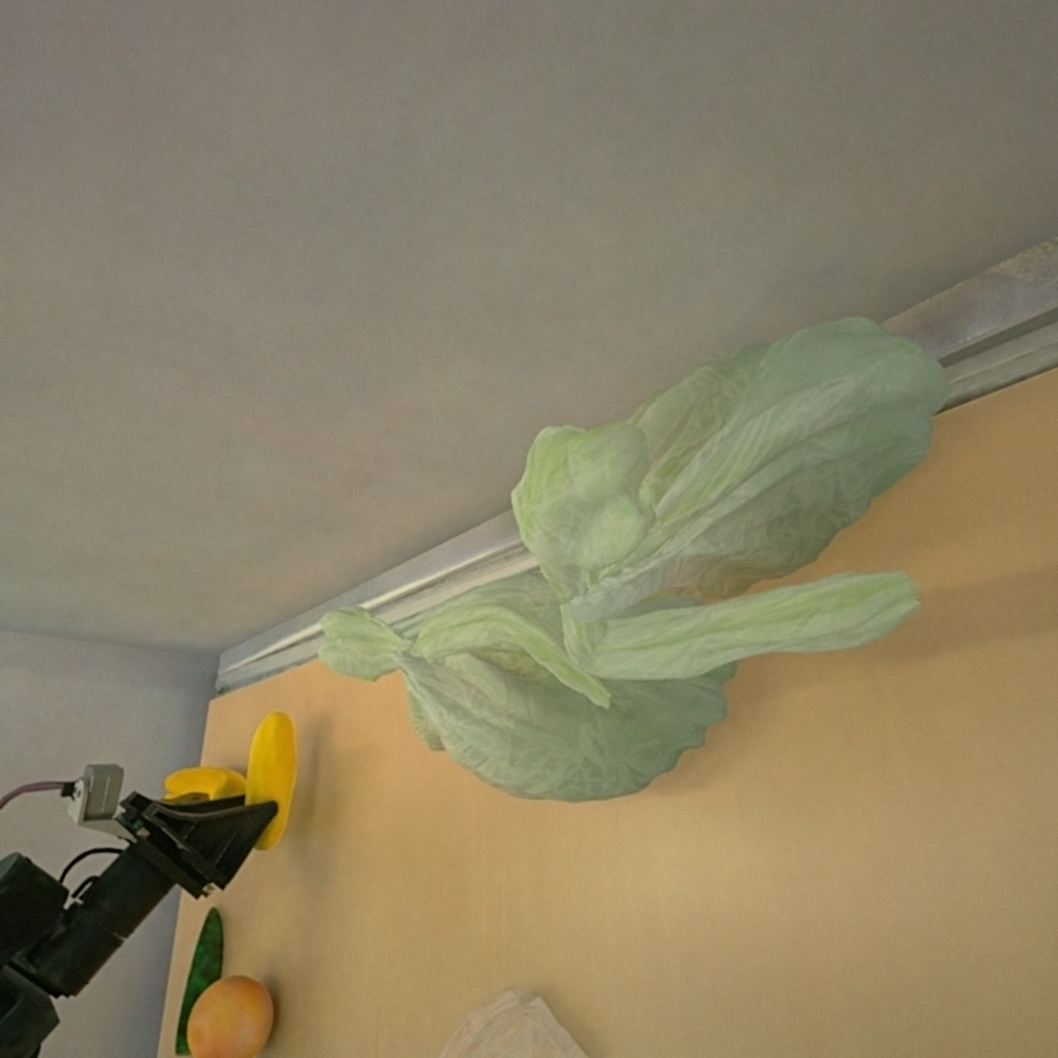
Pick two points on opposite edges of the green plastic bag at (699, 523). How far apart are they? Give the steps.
True size ≈ 20.0 cm
Edge pixels: (540, 568), (920, 462)
Apparent size = √((920 − 540)² + (568 − 462)²) = 395 px
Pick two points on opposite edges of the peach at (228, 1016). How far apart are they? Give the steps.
True size ≈ 7.4 cm
Edge pixels: (190, 1016), (272, 1016)
Apparent size = 272 − 190 = 82 px
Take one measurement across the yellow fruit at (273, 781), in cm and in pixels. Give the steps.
True size ≈ 4.7 cm
Edge pixels: (246, 778), (294, 784)
Apparent size = √((294 − 246)² + (784 − 778)²) = 48 px
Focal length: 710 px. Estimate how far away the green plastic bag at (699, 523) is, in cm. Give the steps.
Distance from the camera = focal length × true size / apparent size = 710 × 20.0 / 395 = 35.9 cm
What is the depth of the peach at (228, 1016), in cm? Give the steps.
Distance from the camera = focal length × true size / apparent size = 710 × 7.4 / 82 = 64.1 cm
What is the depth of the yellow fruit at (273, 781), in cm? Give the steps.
Distance from the camera = focal length × true size / apparent size = 710 × 4.7 / 48 = 69.5 cm
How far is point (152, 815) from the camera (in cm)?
61.7
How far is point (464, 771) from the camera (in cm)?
58.4
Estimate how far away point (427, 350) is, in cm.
41.7
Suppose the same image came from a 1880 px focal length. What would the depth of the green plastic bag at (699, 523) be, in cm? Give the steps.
Distance from the camera = focal length × true size / apparent size = 1880 × 20.0 / 395 = 95.2 cm
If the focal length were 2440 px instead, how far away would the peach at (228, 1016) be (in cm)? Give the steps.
Distance from the camera = focal length × true size / apparent size = 2440 × 7.4 / 82 = 220.2 cm
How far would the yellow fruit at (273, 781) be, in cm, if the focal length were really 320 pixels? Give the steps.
Distance from the camera = focal length × true size / apparent size = 320 × 4.7 / 48 = 31.3 cm
